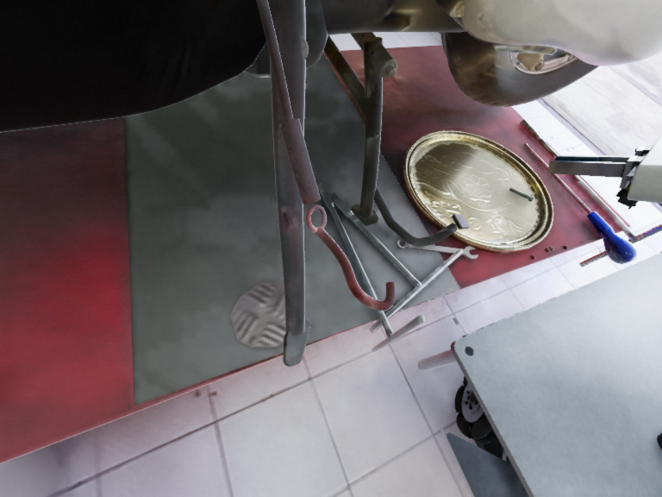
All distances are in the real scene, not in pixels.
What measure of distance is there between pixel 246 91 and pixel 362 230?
37.0cm

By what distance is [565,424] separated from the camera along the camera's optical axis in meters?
0.359

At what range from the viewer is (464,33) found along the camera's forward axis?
39.9 centimetres

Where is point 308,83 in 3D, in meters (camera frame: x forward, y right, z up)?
(0.581, -0.047, 0.342)

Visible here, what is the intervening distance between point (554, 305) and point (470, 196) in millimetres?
216

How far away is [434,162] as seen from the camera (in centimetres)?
51.0

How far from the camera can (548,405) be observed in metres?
0.368

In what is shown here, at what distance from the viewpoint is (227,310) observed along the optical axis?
336 mm

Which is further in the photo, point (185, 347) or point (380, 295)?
point (380, 295)

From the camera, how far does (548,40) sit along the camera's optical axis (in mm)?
275

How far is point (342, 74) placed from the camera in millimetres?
369

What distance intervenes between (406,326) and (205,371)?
219mm

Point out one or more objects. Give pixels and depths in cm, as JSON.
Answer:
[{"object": "metal wrench", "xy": [434, 248], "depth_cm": 41.4}, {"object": "round gold metal disc", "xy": [465, 166], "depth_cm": 51.7}, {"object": "side stand", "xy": [285, 49], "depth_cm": 13.9}, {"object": "blue handled screwdriver", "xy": [623, 254], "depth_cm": 44.4}]

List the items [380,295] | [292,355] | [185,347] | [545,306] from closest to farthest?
[292,355], [185,347], [380,295], [545,306]

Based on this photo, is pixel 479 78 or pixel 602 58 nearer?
pixel 602 58

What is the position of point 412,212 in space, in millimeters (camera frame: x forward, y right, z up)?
(448, 130, 57)

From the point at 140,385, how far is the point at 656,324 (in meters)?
0.735

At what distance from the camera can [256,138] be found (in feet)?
1.583
